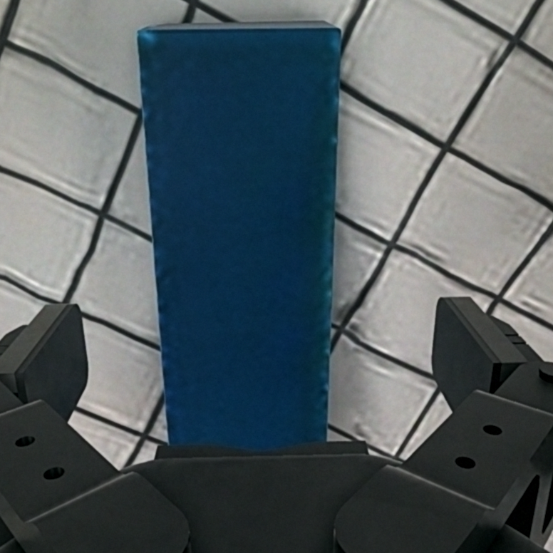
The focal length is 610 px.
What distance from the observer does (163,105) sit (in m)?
0.166

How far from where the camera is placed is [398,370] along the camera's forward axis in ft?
0.757

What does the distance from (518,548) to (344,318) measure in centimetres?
15.6

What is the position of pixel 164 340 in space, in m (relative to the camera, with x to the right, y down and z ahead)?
(-0.035, 0.020, 0.189)

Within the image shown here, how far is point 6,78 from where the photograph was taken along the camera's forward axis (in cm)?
19.5

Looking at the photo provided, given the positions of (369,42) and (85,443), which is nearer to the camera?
(85,443)

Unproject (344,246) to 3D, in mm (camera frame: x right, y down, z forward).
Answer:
(24, -10, 215)

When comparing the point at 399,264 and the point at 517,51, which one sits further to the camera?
the point at 399,264

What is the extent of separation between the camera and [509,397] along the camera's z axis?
0.098m

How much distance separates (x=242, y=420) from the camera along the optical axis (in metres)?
0.199

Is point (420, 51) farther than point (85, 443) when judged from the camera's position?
Yes

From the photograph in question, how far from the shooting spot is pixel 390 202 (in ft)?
0.696

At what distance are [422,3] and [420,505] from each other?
169 mm

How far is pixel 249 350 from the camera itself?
0.626 feet

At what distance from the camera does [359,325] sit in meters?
0.225

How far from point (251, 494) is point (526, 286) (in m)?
0.177

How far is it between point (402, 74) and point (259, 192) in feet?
0.215

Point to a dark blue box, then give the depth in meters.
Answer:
[265,137], 0.170 meters
